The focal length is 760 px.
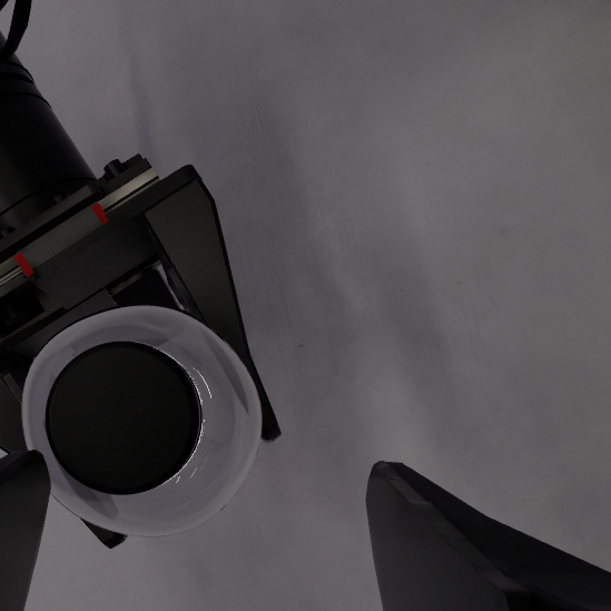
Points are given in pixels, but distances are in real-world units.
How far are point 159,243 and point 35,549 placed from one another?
0.12m

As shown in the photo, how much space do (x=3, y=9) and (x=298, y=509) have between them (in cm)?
49.7

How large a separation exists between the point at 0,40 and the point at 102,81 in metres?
0.33

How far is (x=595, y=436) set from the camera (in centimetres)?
40.3

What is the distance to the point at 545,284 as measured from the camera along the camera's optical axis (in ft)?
1.43

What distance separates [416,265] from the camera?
463mm

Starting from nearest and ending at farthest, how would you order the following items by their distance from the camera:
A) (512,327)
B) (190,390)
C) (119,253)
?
(190,390) → (119,253) → (512,327)

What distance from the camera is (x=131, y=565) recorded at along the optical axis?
1.501 ft

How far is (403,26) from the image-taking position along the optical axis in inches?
20.37

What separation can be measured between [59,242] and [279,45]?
0.36 meters

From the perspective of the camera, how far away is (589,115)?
1.508 feet

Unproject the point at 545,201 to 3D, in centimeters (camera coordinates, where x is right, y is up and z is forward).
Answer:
(13.2, 5.5, 45.1)

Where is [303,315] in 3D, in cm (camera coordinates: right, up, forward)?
(-0.2, -0.7, 47.5)

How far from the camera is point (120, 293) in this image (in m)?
0.34

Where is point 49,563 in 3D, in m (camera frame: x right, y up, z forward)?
(-0.171, -0.172, 0.476)

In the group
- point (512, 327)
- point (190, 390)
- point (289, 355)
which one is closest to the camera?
point (190, 390)

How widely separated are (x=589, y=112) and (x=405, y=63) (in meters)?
0.12

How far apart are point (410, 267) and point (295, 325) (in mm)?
76

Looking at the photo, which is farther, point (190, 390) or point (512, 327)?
point (512, 327)

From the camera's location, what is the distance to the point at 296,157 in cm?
51.3

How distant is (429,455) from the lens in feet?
1.39

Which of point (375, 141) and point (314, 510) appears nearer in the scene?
point (314, 510)

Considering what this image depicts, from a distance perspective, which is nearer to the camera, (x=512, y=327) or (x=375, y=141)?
(x=512, y=327)
